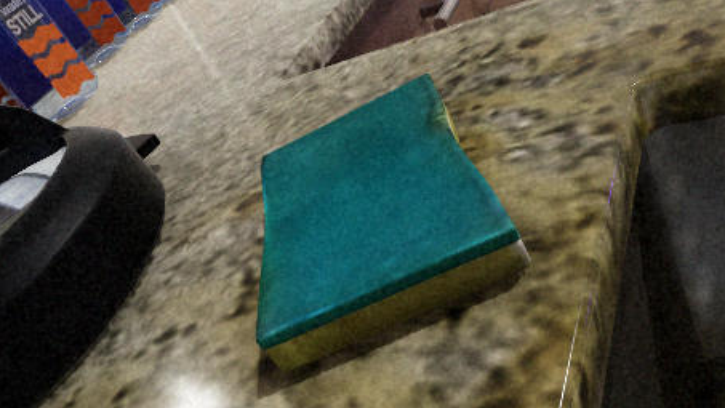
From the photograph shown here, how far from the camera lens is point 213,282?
0.239 m

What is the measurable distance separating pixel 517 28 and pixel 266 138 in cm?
12.7

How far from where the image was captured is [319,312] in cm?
17.1

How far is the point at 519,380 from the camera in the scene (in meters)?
0.143

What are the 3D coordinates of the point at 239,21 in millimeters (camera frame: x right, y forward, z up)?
(-108, 561, 154)

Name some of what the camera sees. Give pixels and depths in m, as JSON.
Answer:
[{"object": "green sponge", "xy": [437, 234], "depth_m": 0.174}, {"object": "water bottle", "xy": [28, 76], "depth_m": 0.579}]

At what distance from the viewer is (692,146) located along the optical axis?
0.745ft

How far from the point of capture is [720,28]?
0.215 meters

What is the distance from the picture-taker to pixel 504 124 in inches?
9.06

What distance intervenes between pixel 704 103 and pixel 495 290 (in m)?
0.098

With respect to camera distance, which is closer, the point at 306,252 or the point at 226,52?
the point at 306,252

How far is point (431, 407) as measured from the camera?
14.8 centimetres

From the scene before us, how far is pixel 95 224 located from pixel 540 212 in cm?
17.0

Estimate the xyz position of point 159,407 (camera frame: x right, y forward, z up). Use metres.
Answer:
(-0.064, 0.194, -0.064)

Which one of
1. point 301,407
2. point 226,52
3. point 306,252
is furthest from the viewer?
point 226,52

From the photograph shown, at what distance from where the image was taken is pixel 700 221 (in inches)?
9.62

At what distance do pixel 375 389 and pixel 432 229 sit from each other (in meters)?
0.046
